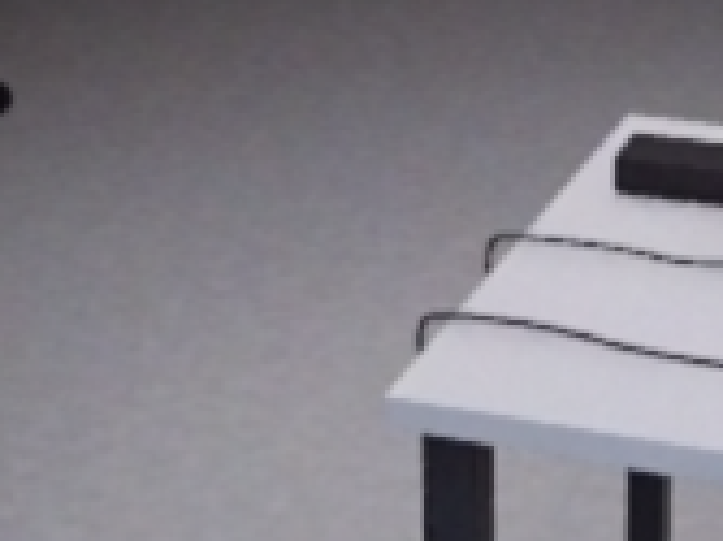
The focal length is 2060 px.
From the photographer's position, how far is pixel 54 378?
2.804 m

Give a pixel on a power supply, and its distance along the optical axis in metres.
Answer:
[660, 153], 1.620 metres

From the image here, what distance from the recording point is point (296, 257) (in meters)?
3.117

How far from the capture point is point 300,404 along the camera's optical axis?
270.5cm

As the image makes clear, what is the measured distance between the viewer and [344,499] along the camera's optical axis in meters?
2.486

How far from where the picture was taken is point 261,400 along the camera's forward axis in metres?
2.721

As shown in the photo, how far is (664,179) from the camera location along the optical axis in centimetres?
161.1

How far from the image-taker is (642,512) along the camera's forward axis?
74.41 inches

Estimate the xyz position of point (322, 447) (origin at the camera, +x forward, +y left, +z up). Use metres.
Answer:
(2.601, 0.048, -0.222)

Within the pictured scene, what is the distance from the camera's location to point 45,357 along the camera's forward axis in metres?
2.862

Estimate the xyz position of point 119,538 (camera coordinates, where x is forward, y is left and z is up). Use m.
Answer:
(2.437, 0.278, -0.311)
